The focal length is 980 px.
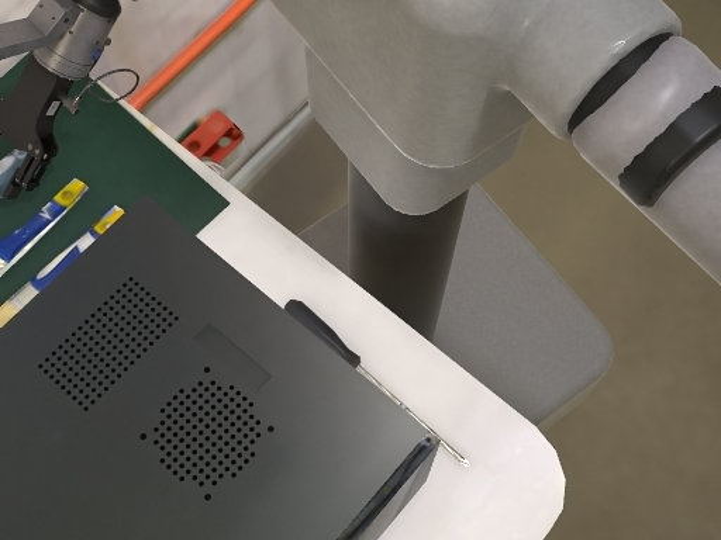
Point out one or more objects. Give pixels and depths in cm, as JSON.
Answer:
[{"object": "blue paint brush", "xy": [52, 208], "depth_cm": 105.4}, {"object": "computer case", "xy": [424, 457], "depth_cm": 78.6}]

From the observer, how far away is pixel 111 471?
2.557 feet

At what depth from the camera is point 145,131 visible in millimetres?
1102

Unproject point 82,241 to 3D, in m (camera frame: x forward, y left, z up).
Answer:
(1.039, 0.296, 0.031)

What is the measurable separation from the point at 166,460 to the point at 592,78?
45.0cm

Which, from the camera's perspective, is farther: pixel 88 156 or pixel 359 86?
pixel 88 156

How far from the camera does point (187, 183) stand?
3.533 ft

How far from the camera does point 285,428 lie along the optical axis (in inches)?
31.26

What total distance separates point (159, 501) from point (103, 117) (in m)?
0.509

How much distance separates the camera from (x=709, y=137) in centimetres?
53.7

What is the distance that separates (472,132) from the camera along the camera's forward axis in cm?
67.7

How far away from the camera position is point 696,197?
560mm

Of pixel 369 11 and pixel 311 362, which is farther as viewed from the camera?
pixel 311 362

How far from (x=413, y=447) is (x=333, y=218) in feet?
2.795

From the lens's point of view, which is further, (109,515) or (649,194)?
(109,515)

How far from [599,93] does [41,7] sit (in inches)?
23.21

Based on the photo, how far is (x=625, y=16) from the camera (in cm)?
55.4

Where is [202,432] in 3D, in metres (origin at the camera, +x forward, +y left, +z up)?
(0.792, 0.129, -0.132)
